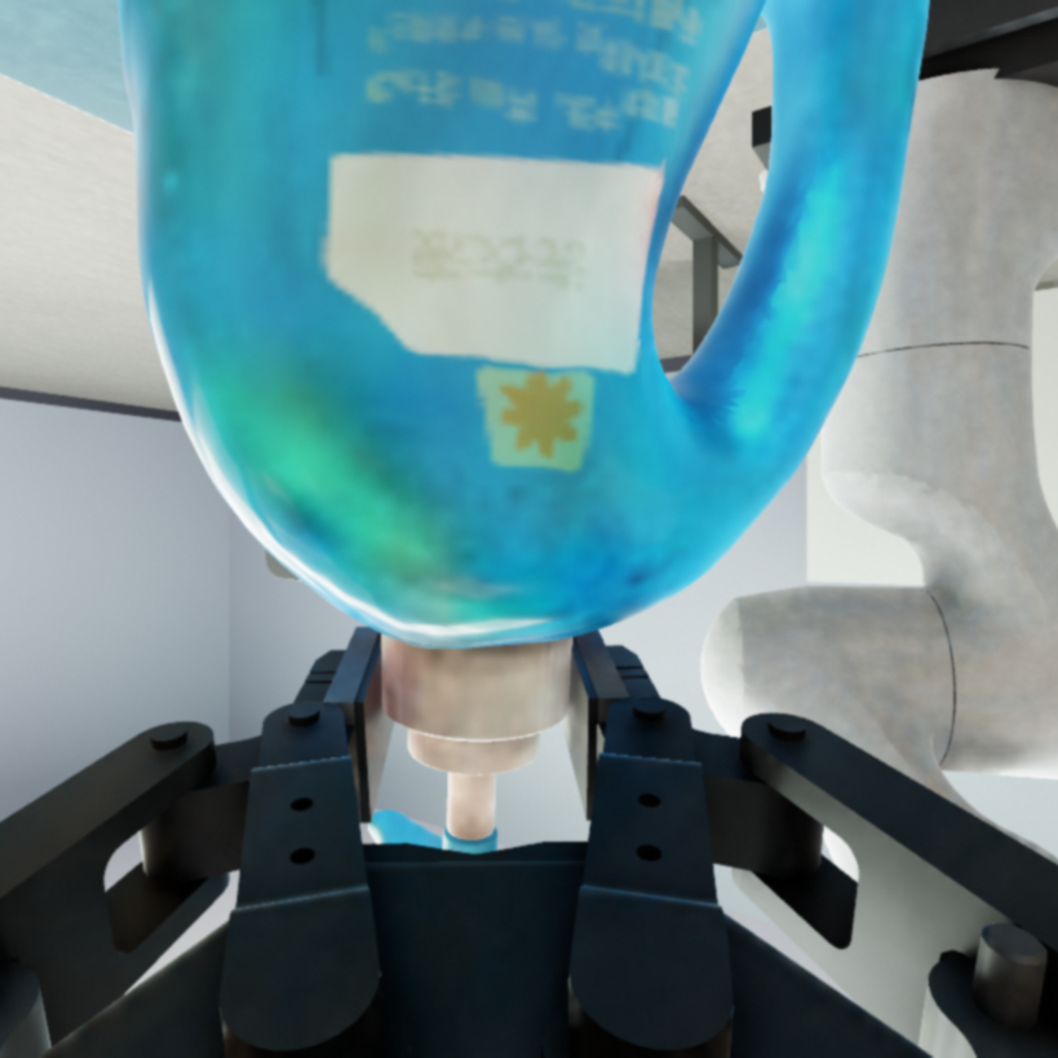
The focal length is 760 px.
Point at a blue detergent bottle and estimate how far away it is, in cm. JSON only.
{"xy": [331, 383], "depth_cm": 10.2}
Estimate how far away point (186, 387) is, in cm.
10.9
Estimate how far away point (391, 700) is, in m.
0.136
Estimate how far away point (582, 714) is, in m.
0.128
